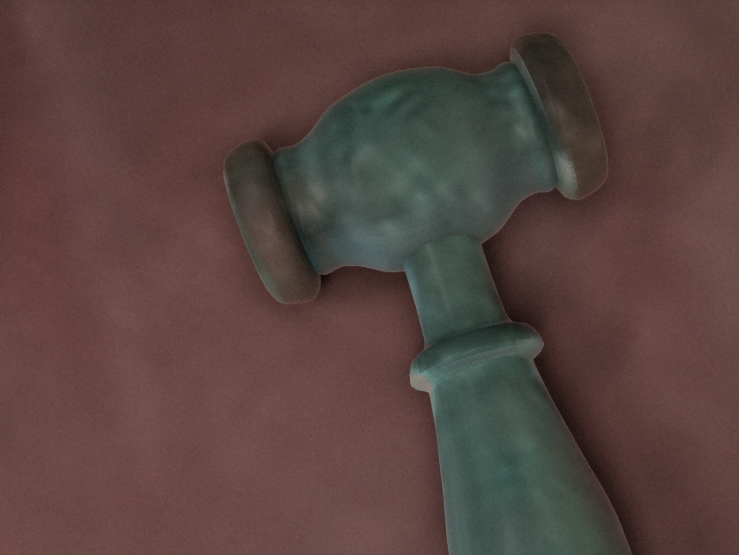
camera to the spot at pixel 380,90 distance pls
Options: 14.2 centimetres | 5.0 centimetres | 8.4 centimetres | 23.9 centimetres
23.9 centimetres
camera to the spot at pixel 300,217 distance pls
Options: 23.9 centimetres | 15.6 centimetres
23.9 centimetres
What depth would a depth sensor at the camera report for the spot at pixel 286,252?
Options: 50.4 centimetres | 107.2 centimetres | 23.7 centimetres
23.7 centimetres
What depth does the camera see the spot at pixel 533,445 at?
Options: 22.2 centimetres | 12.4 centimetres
22.2 centimetres
